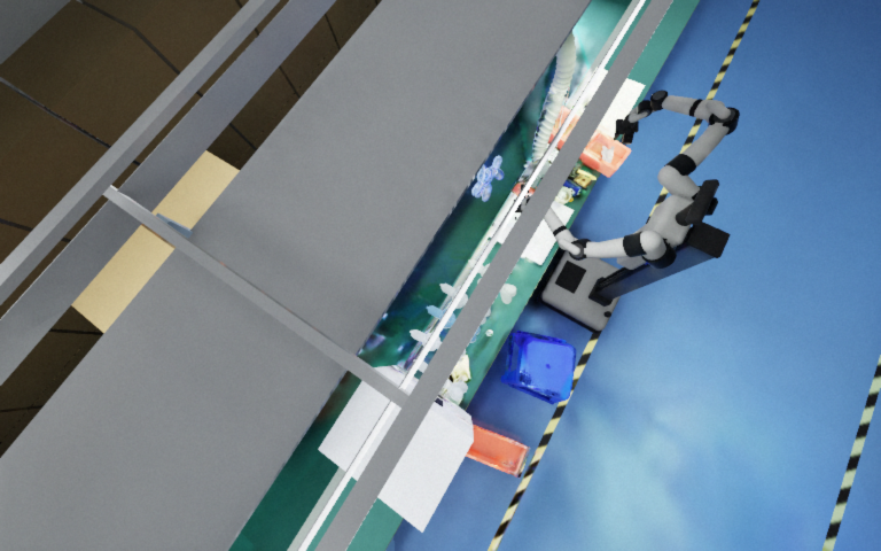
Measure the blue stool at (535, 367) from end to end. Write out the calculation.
Actual span ~ 45.8 cm
Opposite edges: (505, 361), (573, 375)
Apparent span = sqrt((573 - 505)**2 + (375 - 361)**2) = 69 px
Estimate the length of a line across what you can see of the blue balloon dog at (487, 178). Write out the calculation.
Actual span ~ 24.7 cm
Opposite edges: (475, 197), (502, 158)
Apparent span = sqrt((502 - 475)**2 + (197 - 158)**2) = 47 px
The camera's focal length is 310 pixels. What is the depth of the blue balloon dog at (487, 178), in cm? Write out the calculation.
Depth = focal length * actual span / apparent span = 310 * 24.7 / 47 = 162.9 cm
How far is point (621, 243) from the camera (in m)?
1.198
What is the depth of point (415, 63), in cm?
105.6
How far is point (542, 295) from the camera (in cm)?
225.1
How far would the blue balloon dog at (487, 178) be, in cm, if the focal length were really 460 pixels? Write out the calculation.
Depth = focal length * actual span / apparent span = 460 * 24.7 / 47 = 241.7 cm
